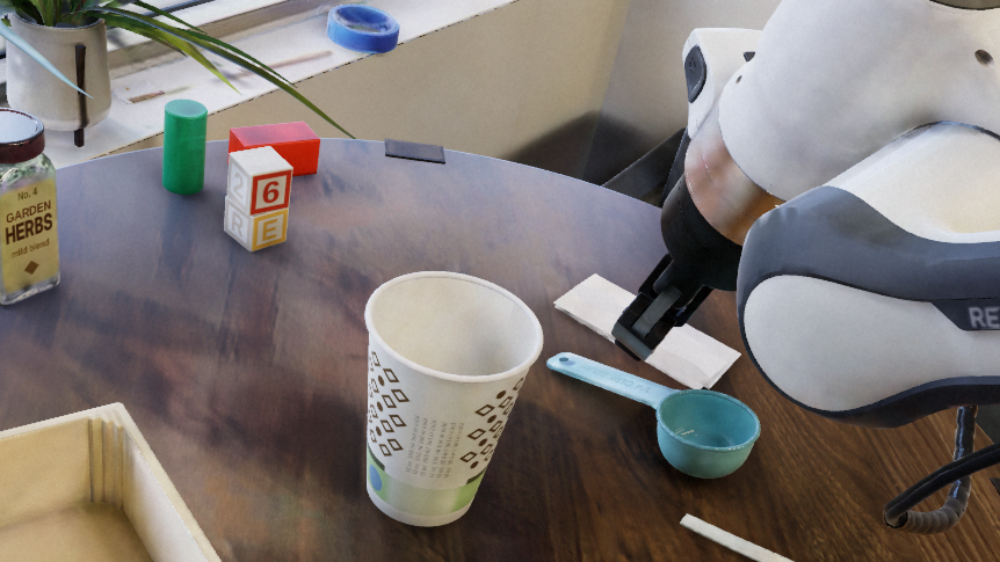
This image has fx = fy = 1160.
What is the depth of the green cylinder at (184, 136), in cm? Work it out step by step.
Physical span ≈ 6.5 cm
Edges: (183, 194), (186, 99)
Span in pixels = √((186 − 183)² + (194 − 99)²) = 95 px
Distance = focal length × physical span / span in pixels = 1160 × 6.5 / 95 = 79.4 cm
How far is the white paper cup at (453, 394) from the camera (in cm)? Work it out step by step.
Physical span ≈ 13.1 cm
Edges: (453, 272), (455, 520)
Span in pixels = √((455 − 453)² + (520 − 272)²) = 248 px
Distance = focal length × physical span / span in pixels = 1160 × 13.1 / 248 = 61.3 cm
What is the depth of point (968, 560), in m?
0.69
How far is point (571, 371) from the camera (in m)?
0.73
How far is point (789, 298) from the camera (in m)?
0.44
